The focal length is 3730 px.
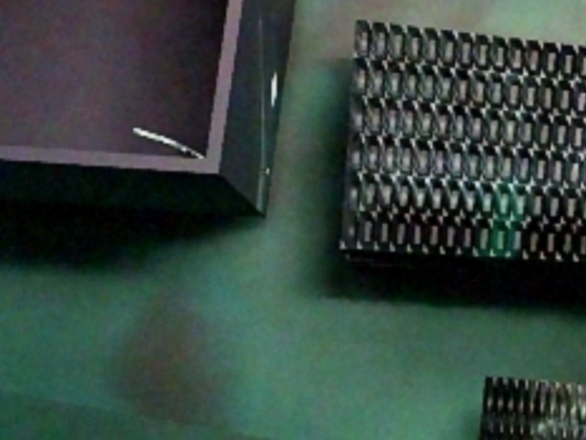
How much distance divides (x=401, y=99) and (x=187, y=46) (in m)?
0.261

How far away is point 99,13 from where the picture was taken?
134.24 inches

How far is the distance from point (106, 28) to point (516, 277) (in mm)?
447

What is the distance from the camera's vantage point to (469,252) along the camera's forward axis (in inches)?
125.41

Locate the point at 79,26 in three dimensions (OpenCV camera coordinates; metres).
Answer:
(-0.194, -0.176, 3.411)

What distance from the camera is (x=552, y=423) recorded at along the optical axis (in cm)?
316.2

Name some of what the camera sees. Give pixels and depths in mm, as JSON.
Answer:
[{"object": "black perforated tray", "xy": [572, 126], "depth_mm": 3189}, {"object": "dark crate", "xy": [94, 51], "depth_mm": 3404}]

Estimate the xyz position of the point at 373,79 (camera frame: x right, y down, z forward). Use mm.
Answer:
(69, -122, 3229)

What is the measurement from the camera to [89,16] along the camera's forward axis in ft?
11.191

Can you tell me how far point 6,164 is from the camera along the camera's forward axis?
3.200 metres

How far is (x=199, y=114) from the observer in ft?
11.078

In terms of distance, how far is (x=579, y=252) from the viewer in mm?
3173

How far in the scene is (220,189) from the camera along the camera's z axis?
3.223 meters
